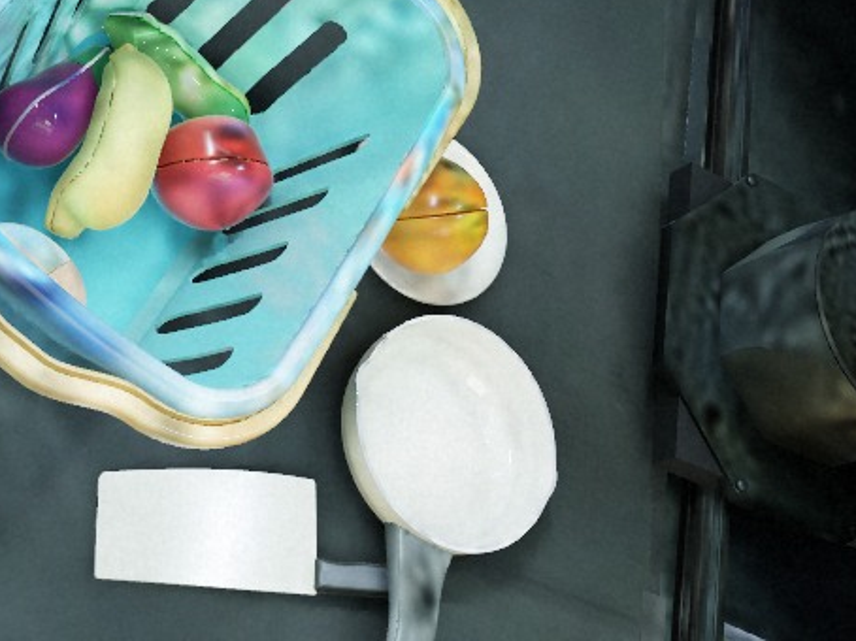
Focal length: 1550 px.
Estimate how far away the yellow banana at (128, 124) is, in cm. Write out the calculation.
True size: about 8.1 cm
Opposite edges: (84, 230), (155, 62)
Size in pixels = sqrt((155 - 84)^2 + (230 - 62)^2) = 182 px
Distance = focal length * true size / size in pixels = 1550 * 8.1 / 182 = 69.0 cm
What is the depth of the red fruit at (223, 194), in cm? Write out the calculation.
True size: about 5.3 cm
Opposite edges: (153, 194), (269, 194)
Size in pixels = 269 - 153 = 116 px
Distance = focal length * true size / size in pixels = 1550 * 5.3 / 116 = 70.8 cm
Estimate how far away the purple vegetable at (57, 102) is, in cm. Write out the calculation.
True size: about 3.7 cm
Opposite edges: (42, 71), (78, 146)
Size in pixels = sqrt((78 - 42)^2 + (146 - 71)^2) = 83 px
Distance = focal length * true size / size in pixels = 1550 * 3.7 / 83 = 69.1 cm
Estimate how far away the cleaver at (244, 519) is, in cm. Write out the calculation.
True size: about 5.3 cm
Opposite edges: (239, 589), (248, 471)
Size in pixels = sqrt((248 - 239)^2 + (589 - 471)^2) = 118 px
Distance = focal length * true size / size in pixels = 1550 * 5.3 / 118 = 69.6 cm
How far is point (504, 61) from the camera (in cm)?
89.9
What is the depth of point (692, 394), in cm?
83.7
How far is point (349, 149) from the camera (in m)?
0.810
